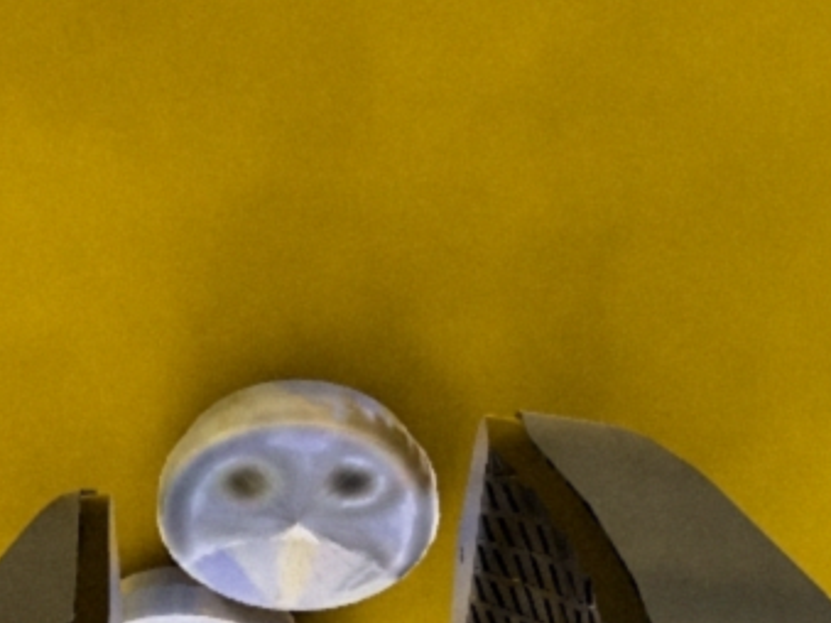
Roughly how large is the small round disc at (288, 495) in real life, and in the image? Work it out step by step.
Real size ≈ 2.5 cm
Edge pixels: (156, 495), (435, 495)
Size in pixels = 435 − 156 = 279 px
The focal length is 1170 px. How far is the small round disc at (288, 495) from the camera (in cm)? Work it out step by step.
Depth = focal length × real size ÷ size in pixels = 1170 × 2.5 ÷ 279 = 10.5 cm
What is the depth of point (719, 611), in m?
0.063
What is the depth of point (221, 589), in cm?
11.2
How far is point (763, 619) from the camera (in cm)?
6.2
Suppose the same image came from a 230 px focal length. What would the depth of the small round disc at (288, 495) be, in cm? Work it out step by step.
Depth = focal length × real size ÷ size in pixels = 230 × 2.5 ÷ 279 = 2.1 cm
